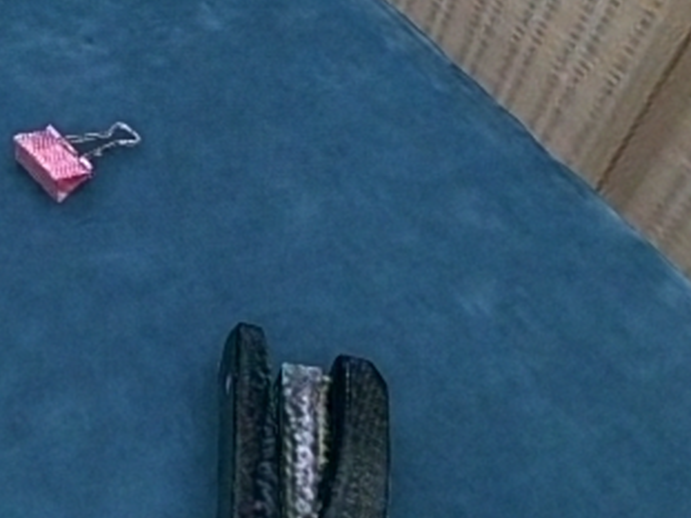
**Measure the spot at 332,483 to the black stapler at 281,496, straight line.**
0.8 inches

**How far into the scene is the pink binder clip at 45,167, counting from the camera?**
15.3 inches

**Does the gap between the lens and the spot at 378,383 exceed 10 inches? Answer yes or no.**
yes

**The black stapler at 281,496 is how far from the camera?**
12.1 inches

**What distance is the spot at 329,441 from the camera at?**
13.3 inches

